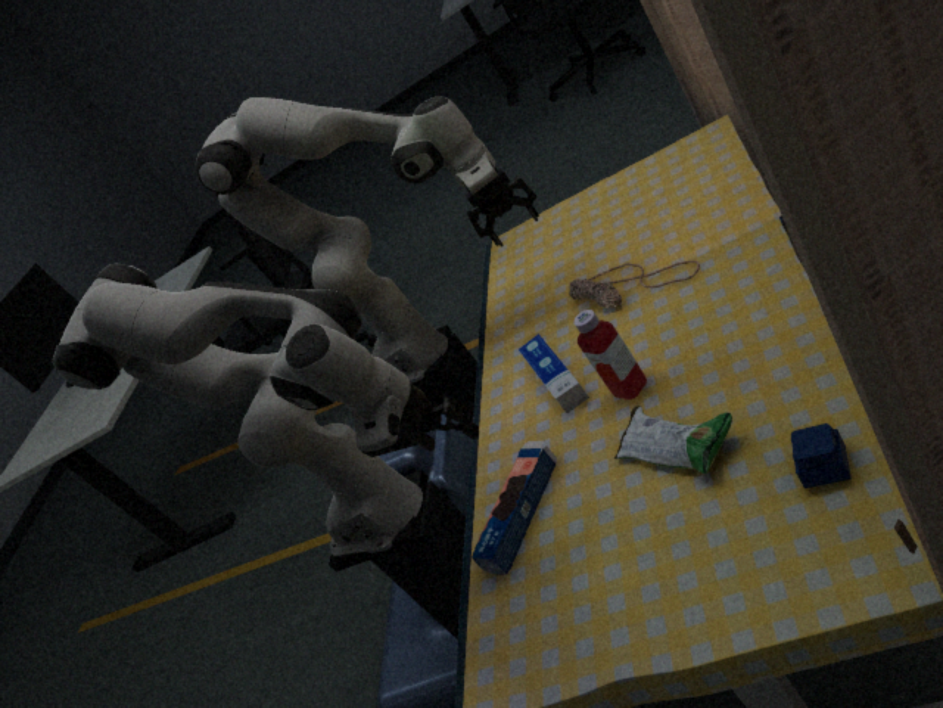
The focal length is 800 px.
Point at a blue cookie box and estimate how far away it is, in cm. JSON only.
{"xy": [504, 530], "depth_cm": 135.2}
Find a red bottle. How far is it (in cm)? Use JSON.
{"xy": [618, 360], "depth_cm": 143.2}
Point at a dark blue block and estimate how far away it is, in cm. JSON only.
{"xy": [814, 450], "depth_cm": 110.5}
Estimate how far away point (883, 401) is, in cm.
70.7
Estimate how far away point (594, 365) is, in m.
1.456
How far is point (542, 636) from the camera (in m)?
1.214
